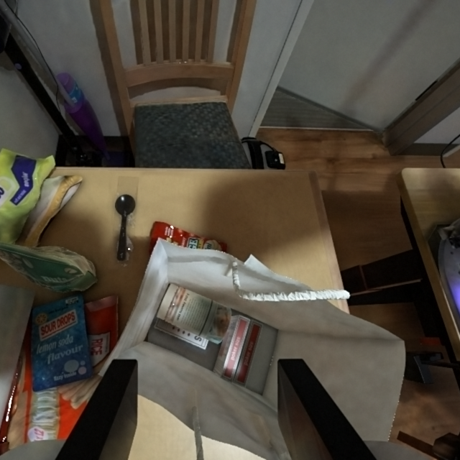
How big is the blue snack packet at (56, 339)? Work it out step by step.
Real size: about 12.3 cm
Opposite edges: (52, 302), (63, 384)
Size in the image = sqrt((63 - 52)^2 + (384 - 302)^2) = 83 px
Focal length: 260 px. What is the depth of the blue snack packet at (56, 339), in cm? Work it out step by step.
Distance = focal length * real size / size in the image = 260 * 12.3 / 83 = 38.5 cm
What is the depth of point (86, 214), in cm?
50.3
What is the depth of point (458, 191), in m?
0.57
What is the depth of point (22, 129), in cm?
102.3
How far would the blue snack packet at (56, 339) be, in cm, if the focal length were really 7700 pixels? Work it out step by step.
Distance = focal length * real size / size in the image = 7700 * 12.3 / 83 = 1141.1 cm
